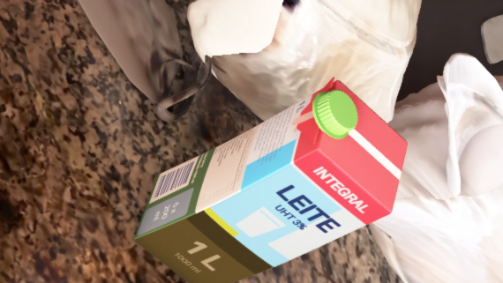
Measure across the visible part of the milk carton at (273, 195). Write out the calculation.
True size ≈ 10.4 cm
Edges: (239, 135), (305, 252)
Apparent size = sqrt((305 - 239)^2 + (252 - 135)^2) = 134 px
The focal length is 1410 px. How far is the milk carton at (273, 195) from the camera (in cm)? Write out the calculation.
Depth = focal length * true size / apparent size = 1410 * 10.4 / 134 = 109.4 cm
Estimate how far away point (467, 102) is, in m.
1.22
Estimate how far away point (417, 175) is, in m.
1.24
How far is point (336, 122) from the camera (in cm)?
98.1
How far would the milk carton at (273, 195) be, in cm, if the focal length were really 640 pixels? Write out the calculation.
Depth = focal length * true size / apparent size = 640 * 10.4 / 134 = 49.7 cm
